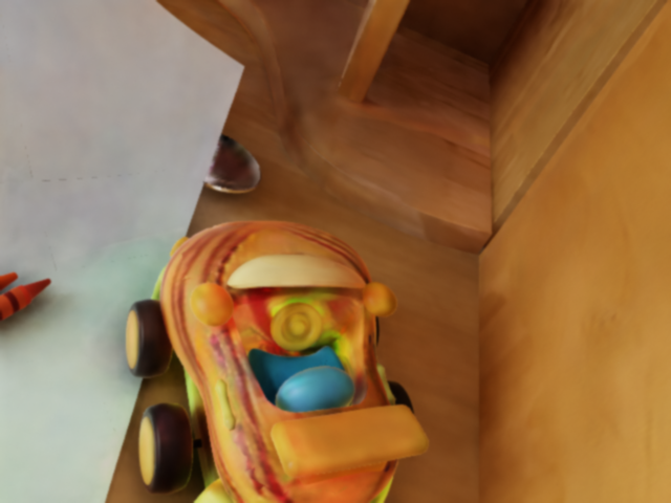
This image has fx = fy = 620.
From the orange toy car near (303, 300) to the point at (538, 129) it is 195 millimetres.
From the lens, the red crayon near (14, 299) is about 219 millimetres away.
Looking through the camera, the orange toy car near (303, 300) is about 212 millimetres away.
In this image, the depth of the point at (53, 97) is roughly 258 millimetres.
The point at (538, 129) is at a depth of 340 millimetres.
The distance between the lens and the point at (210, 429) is 193 millimetres.
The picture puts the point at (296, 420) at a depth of 175 millimetres.
